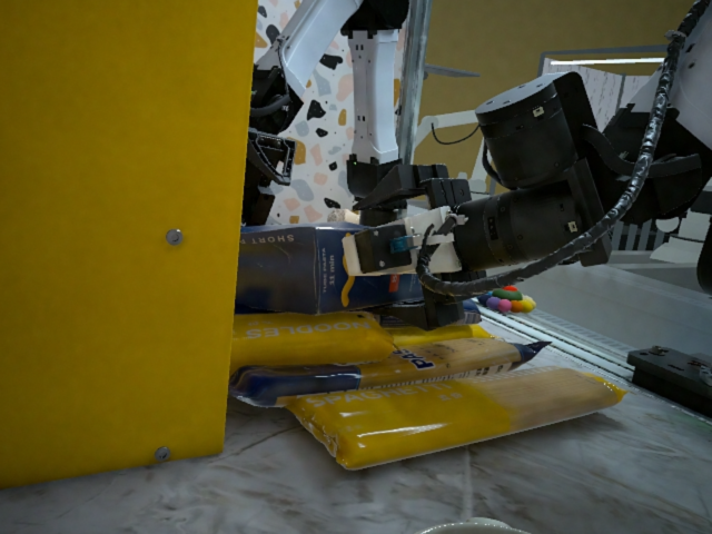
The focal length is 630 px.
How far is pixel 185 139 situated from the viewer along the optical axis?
0.336m

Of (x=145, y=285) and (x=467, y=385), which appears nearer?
(x=145, y=285)

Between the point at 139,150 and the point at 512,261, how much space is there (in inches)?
11.30

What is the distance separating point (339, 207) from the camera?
1378mm

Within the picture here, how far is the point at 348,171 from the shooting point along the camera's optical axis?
1.011 m

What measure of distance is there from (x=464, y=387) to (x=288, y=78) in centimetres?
49.2

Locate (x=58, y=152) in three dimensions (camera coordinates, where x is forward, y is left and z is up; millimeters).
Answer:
(308, 145, 56)

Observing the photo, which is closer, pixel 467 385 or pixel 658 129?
pixel 658 129

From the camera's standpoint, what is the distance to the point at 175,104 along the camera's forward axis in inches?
12.96

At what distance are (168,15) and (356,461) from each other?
0.270 meters

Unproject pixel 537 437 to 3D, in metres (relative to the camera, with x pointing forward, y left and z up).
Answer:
(0.471, -0.136, -0.128)

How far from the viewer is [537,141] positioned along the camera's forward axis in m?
0.426

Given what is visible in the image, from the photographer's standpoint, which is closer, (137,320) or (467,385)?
(137,320)

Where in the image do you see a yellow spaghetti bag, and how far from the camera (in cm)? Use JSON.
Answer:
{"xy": [514, 405], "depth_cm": 45.9}

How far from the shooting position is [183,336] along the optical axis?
1.193ft

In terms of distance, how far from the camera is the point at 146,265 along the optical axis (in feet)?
1.124

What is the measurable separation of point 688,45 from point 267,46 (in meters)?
0.910

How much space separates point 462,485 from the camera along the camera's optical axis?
393mm
